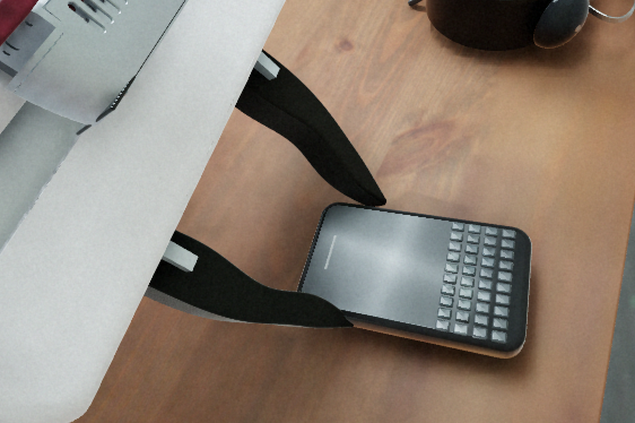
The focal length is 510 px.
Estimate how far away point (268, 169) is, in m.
0.310
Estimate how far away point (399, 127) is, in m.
0.311
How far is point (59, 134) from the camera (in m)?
0.141
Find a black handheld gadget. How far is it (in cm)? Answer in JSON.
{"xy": [417, 287], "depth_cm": 22.4}
